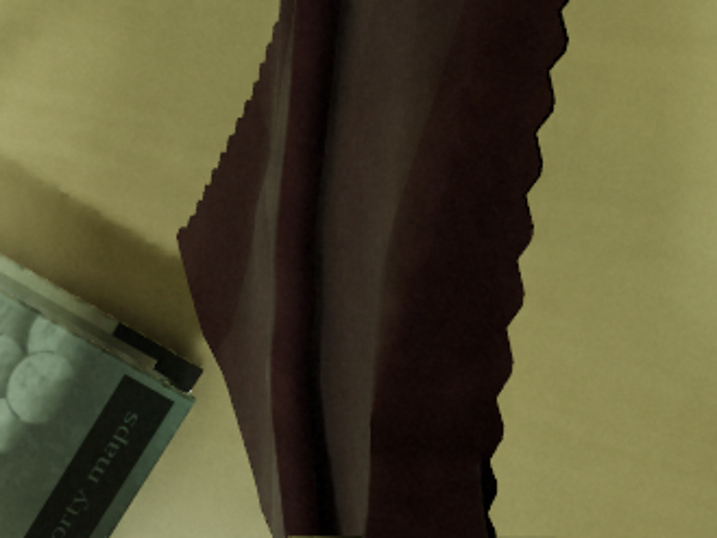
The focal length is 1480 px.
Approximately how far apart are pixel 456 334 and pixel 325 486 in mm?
74

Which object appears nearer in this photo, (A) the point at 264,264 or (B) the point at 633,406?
(A) the point at 264,264

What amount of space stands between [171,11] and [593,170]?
0.11 m

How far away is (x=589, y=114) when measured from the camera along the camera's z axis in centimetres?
35.5

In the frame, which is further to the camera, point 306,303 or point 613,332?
point 613,332

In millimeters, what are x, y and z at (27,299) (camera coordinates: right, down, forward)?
(-81, 8, 368)

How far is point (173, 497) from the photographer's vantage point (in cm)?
38.8

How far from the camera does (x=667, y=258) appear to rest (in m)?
0.36

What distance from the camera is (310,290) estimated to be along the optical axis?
7.01 inches

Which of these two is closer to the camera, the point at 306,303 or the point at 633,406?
the point at 306,303

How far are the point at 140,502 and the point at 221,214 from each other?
0.526 feet

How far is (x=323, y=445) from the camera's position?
178 mm

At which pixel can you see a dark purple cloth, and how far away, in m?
(426, 7), 0.136 m

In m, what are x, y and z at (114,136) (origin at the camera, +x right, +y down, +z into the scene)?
(-0.059, -0.032, 0.359)

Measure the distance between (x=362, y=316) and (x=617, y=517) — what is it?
24.8 centimetres

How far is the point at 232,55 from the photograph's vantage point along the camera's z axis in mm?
353

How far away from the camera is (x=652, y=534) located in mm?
388

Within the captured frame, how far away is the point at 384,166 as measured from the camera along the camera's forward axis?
0.15m
